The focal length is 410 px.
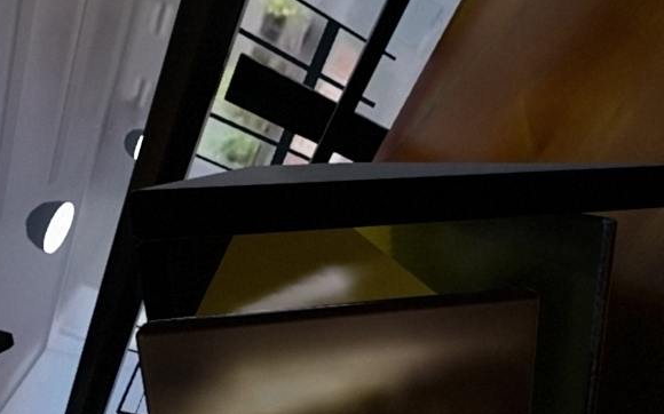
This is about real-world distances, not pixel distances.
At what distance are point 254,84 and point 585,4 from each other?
16.24 inches

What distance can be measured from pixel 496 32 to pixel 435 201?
37.8cm

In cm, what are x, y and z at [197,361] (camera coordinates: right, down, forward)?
(-1.2, 1.4, 3.5)

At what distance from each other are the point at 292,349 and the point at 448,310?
0.015 meters

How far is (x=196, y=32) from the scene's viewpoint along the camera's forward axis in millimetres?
513

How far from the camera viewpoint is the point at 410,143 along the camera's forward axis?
1.457ft

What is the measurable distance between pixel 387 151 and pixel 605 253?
459 millimetres

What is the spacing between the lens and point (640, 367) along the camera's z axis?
0.148m

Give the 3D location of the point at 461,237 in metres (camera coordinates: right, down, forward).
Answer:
(0.025, 0.007, 0.079)

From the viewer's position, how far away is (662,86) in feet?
0.646

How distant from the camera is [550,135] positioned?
0.252 metres

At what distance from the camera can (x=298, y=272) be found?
0.068m

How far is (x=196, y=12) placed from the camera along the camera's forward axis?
1.657 ft

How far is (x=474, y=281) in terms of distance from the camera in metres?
0.074

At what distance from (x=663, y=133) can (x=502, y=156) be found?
106mm

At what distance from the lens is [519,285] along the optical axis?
61mm

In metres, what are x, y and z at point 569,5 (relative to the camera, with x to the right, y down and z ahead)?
(0.159, -0.131, 0.291)

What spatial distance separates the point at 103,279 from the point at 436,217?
2.279 feet
